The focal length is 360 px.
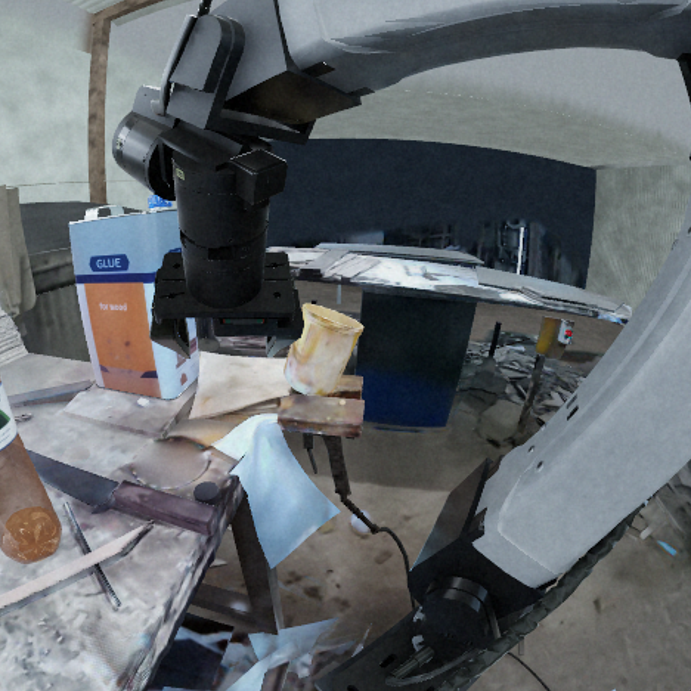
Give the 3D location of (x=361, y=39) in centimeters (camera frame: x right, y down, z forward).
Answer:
(1.0, -11.6, 10.3)

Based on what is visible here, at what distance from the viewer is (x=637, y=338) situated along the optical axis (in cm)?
10.6

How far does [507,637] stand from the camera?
0.373 feet

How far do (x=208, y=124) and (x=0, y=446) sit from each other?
0.290 m

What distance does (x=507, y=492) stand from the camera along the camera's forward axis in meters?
0.143

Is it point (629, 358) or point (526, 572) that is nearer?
point (629, 358)

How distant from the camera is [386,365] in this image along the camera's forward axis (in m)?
1.890

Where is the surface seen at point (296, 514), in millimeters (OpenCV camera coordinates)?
(-73, 268, 528)

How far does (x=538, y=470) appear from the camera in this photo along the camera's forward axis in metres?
0.132

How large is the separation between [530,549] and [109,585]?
1.097 ft

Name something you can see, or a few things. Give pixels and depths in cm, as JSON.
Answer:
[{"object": "hand saw", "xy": [139, 499], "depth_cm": 31.7}, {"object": "light blue rag", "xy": [278, 474], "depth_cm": 51.8}, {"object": "beige square sheet", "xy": [222, 383], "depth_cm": 56.4}, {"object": "brown plastic bottle", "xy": [11, 501], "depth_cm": 19.2}, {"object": "board", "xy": [93, 402], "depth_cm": 49.0}, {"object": "yellow cylindrical container", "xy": [331, 338], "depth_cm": 49.6}]

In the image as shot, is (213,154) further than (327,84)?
Yes

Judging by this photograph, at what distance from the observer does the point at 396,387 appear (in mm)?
1939

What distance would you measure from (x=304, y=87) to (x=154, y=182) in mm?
115

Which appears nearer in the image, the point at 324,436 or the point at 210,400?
the point at 210,400

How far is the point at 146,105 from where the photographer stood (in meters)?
0.174

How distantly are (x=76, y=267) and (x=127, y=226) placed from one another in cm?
13.3

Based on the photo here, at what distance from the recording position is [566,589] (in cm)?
11.5
